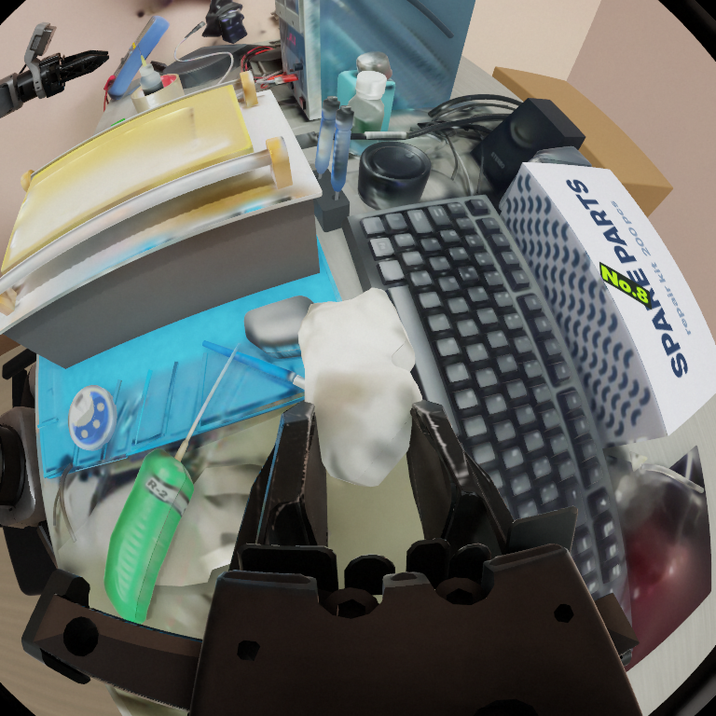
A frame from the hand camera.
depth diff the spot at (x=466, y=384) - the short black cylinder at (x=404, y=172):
-1.5in
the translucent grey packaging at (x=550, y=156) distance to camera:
9.2in
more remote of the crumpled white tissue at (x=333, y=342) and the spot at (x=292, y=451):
the crumpled white tissue at (x=333, y=342)
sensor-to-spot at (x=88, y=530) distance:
7.3in
